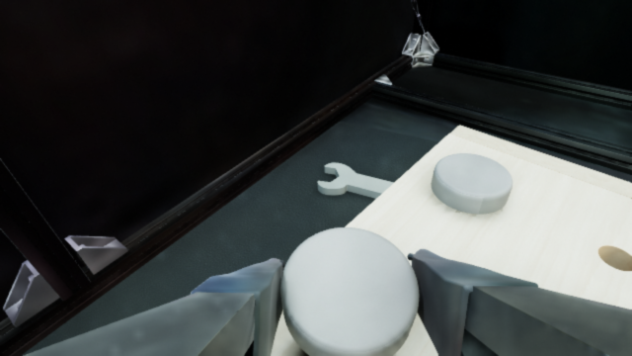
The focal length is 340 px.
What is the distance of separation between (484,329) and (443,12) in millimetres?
627

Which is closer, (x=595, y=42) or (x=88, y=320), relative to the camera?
(x=88, y=320)

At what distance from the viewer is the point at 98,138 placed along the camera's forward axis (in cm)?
25.1

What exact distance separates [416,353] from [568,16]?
1.936 feet

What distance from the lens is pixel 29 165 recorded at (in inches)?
8.77

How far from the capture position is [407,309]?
7.8 cm

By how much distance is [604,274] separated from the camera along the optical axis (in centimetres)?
12.6

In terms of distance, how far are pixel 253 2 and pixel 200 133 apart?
0.129 metres

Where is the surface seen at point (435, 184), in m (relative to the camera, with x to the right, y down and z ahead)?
(0.055, 0.003, 0.158)

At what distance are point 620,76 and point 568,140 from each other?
24.5 centimetres

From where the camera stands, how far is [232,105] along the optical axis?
342mm

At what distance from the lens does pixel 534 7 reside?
0.512m

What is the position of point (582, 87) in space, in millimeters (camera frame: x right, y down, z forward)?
(381, -130, 494)

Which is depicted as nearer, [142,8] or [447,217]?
[447,217]

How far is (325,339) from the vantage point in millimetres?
73

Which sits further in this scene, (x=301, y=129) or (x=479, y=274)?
(x=301, y=129)

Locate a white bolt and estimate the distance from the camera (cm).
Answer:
(356, 270), 8.5 cm

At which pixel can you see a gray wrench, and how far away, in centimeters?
(361, 185), 35.2 centimeters

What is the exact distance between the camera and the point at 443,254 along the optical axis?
13.6 centimetres
